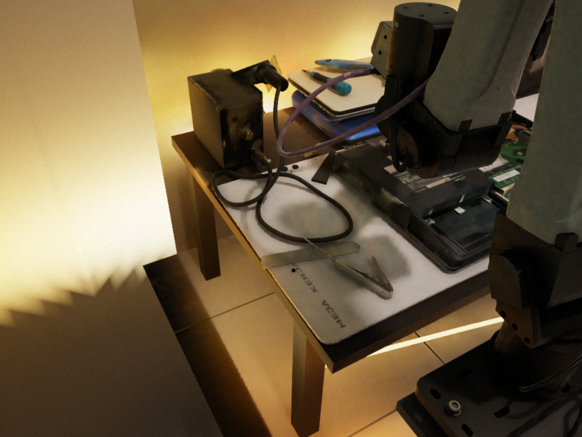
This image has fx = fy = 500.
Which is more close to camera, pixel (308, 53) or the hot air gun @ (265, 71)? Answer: The hot air gun @ (265, 71) is in front.
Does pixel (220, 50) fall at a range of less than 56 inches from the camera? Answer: yep
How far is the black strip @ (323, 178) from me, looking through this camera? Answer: Close to 27.3 inches.
